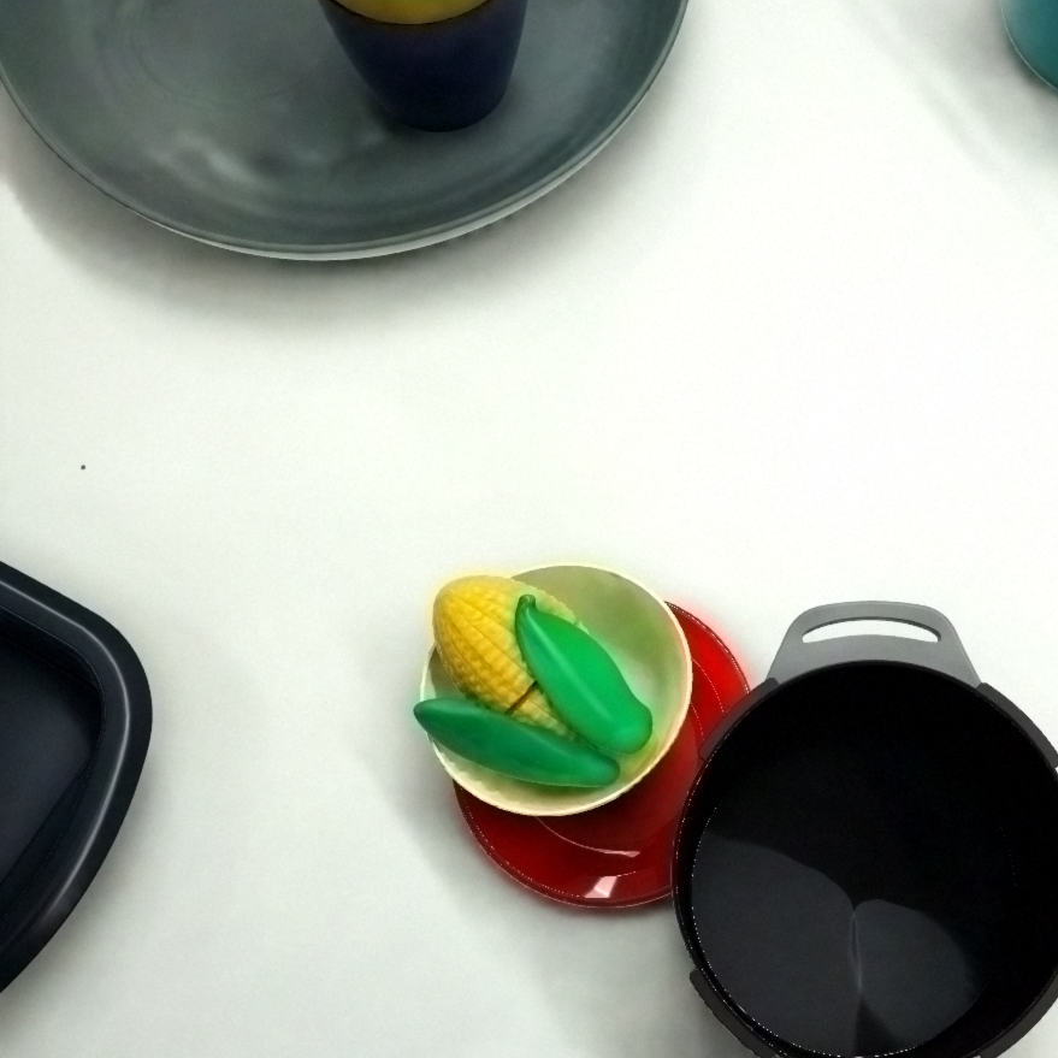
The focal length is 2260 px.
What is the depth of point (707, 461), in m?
0.756
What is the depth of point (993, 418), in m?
0.764
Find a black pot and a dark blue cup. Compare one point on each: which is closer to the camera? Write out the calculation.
Black pot: pixel (817, 941), depth ~ 68.9 cm
Dark blue cup: pixel (444, 90), depth ~ 75.9 cm
Depths: 68.9 < 75.9
Closer: black pot
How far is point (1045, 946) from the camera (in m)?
0.636
